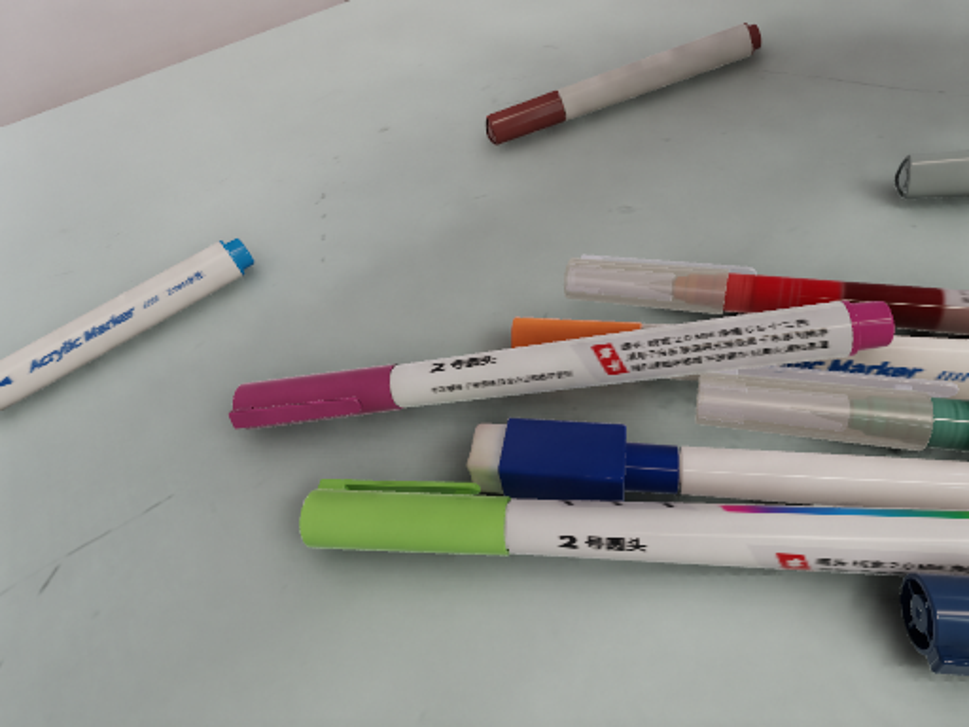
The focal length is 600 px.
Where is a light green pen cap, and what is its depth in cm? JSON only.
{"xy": [377, 510], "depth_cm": 11.4}
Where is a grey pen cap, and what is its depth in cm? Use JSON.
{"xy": [922, 180], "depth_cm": 16.1}
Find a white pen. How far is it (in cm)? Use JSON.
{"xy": [739, 40], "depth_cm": 24.7}
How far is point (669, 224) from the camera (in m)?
0.180
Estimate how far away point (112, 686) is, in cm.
11.1
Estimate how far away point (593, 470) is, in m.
0.110
